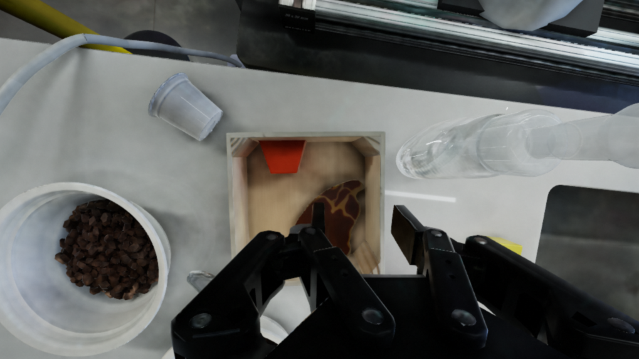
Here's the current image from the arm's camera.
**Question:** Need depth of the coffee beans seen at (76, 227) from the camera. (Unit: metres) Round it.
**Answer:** It's 0.25m away.

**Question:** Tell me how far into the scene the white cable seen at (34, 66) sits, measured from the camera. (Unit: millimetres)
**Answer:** It's 218mm away.

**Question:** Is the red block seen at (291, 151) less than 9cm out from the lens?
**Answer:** nope

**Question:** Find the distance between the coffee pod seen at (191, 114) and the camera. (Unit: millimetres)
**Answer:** Somewhere near 216mm.

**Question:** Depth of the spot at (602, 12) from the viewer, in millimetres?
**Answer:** I'd say 294mm.

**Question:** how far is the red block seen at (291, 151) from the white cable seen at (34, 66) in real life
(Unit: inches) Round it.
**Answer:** 10in

